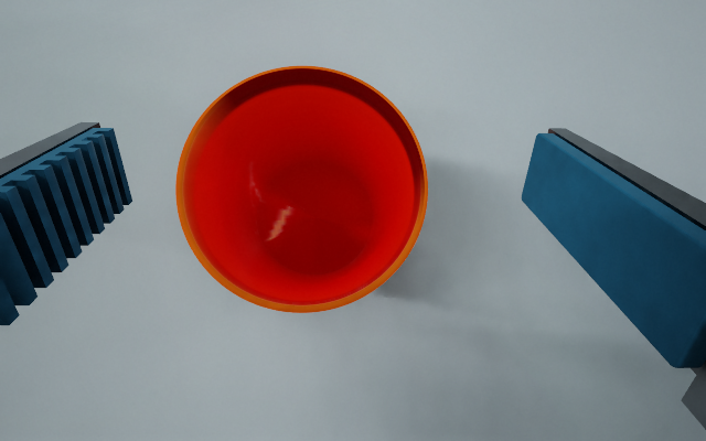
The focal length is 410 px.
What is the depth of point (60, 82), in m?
0.19
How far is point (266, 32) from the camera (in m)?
0.20
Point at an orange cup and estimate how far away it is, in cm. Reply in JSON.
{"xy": [307, 142], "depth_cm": 16.4}
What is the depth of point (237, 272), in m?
0.12
